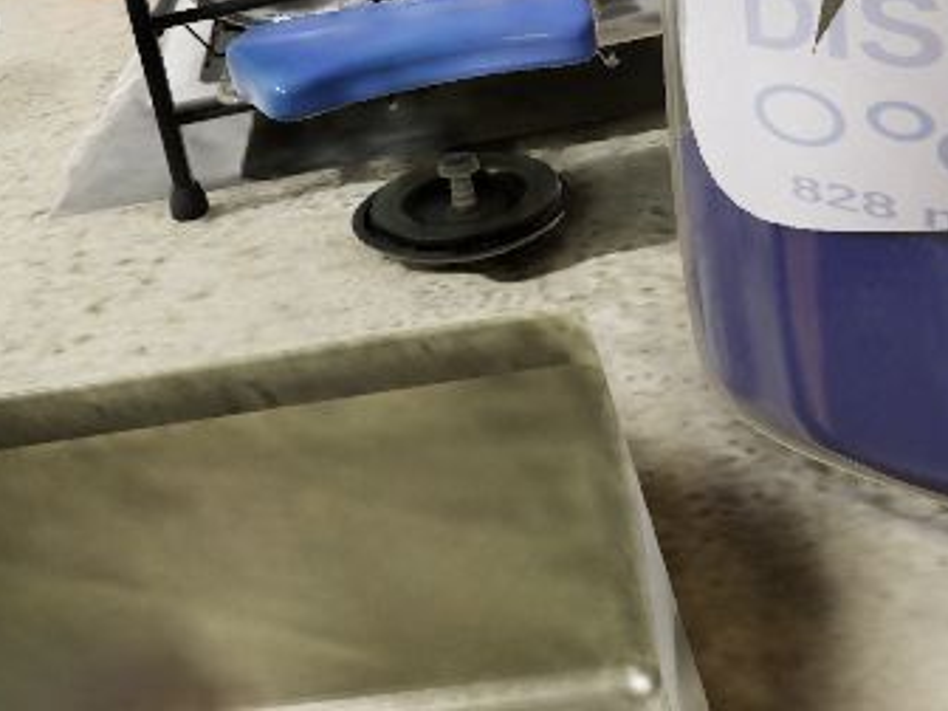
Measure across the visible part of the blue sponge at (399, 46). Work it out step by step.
Physical size ≈ 11.5 cm
Edges: (231, 81), (592, 7)
Apparent size = √((592 − 231)² + (81 − 7)²) = 369 px
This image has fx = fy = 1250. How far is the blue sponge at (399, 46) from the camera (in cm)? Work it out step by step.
Depth = focal length × physical size / apparent size = 1250 × 11.5 / 369 = 39.0 cm
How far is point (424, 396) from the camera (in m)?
0.407
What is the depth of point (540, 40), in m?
0.374
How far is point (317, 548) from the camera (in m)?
0.434
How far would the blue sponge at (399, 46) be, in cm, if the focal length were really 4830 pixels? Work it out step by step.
Depth = focal length × physical size / apparent size = 4830 × 11.5 / 369 = 150.5 cm
